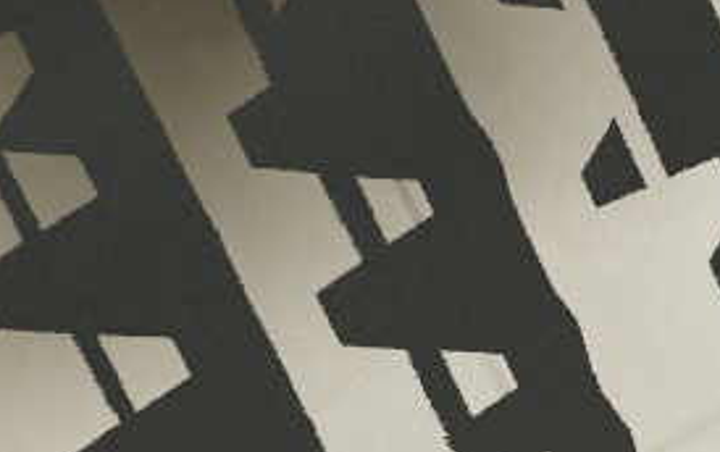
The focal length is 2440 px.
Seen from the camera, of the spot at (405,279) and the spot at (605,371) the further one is the spot at (605,371).
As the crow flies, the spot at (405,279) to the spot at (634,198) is 0.5 metres.
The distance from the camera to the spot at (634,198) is 1.3 metres.
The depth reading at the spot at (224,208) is 1.2 metres.
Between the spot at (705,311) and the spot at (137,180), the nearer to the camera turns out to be the spot at (137,180).
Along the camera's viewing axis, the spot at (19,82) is 1.2 metres out.
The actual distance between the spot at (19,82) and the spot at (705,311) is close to 0.4 metres.
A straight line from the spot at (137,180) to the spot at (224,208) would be 0.4 metres long.
